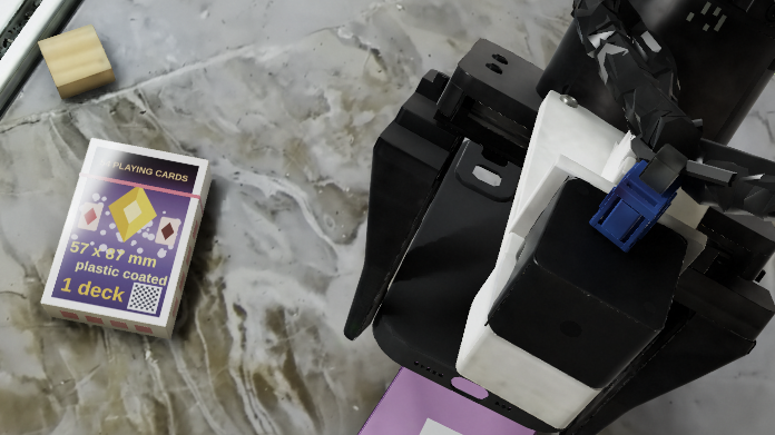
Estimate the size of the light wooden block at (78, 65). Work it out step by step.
True span ≈ 3.2 cm
Endpoints: (66, 32), (87, 90)
Apparent span = √((87 − 66)² + (90 − 32)²) = 62 px
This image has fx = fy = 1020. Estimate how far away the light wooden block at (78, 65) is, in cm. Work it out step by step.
Depth = focal length × true span / apparent span = 1020 × 3.2 / 62 = 52.6 cm
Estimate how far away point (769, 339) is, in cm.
52.3
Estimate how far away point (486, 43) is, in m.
0.33
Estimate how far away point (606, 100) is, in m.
0.28
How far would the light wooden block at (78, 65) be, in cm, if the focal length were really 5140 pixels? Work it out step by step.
Depth = focal length × true span / apparent span = 5140 × 3.2 / 62 = 265.3 cm
